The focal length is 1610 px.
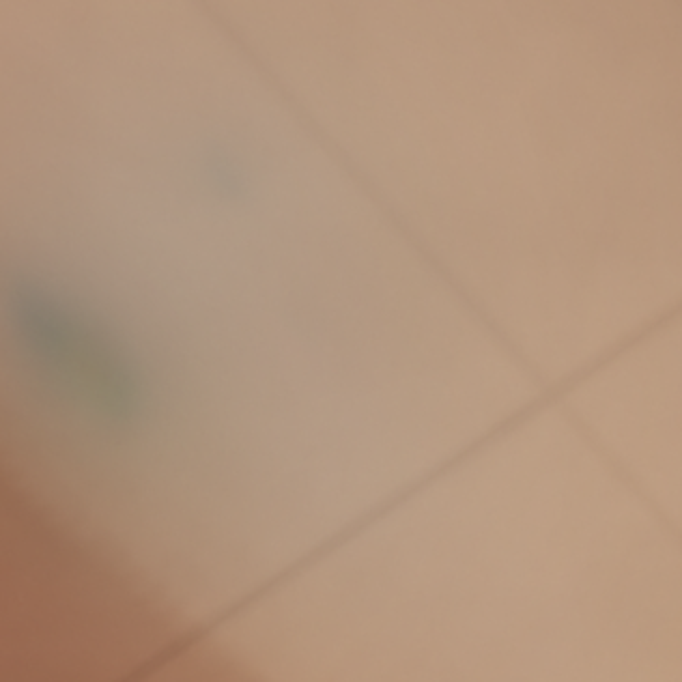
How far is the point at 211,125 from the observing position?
70.3cm

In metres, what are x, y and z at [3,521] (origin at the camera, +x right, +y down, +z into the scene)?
(-0.170, 0.091, 0.797)

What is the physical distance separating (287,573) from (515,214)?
22.4 cm

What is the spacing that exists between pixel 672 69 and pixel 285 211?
0.18 meters

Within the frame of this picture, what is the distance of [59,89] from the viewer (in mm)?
693

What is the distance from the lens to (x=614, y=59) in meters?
0.70

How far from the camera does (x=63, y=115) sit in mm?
698

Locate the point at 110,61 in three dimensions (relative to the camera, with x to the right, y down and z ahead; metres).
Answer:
(-0.099, -0.120, 0.688)

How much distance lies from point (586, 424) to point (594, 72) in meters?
0.18

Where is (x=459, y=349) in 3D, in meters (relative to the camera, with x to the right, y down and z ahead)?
(0.056, 0.004, 0.760)

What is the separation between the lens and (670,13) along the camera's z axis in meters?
0.69

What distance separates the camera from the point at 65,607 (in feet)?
2.70

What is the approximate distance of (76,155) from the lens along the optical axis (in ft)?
2.32

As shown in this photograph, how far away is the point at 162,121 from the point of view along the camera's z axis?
701mm

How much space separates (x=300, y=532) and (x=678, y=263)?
0.23 m

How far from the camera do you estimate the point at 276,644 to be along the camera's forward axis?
84.0 centimetres
